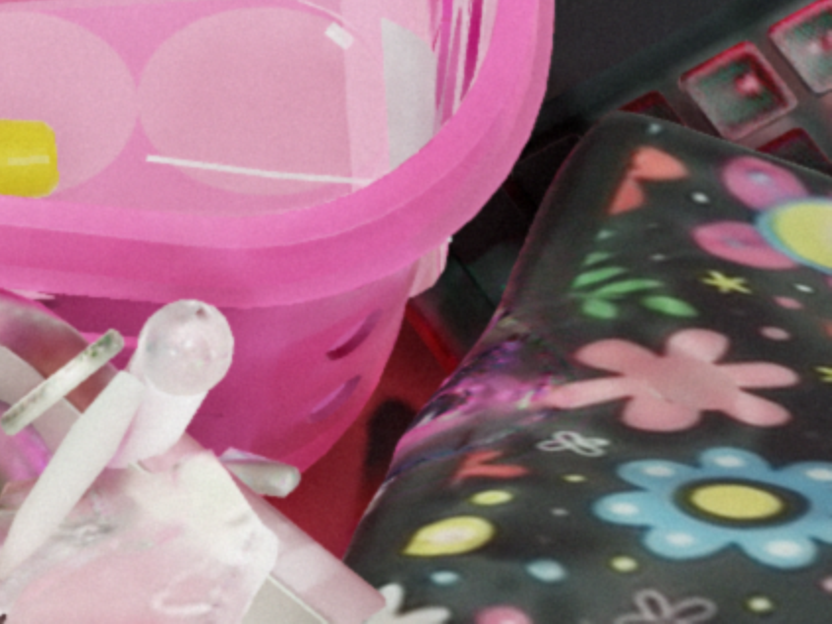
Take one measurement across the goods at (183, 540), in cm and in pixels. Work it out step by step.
Actual span ≈ 3.4 cm
Endpoints: (64, 438), (251, 599)
Apparent span = √((251 − 64)² + (599 − 438)²) = 247 px
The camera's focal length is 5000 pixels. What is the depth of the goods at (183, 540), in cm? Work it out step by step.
Depth = focal length × actual span / apparent span = 5000 × 3.4 / 247 = 68.8 cm
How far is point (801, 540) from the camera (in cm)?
72.1
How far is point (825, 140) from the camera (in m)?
0.864
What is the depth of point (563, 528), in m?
0.717
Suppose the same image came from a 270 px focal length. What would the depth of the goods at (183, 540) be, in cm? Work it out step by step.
Depth = focal length × actual span / apparent span = 270 × 3.4 / 247 = 3.7 cm
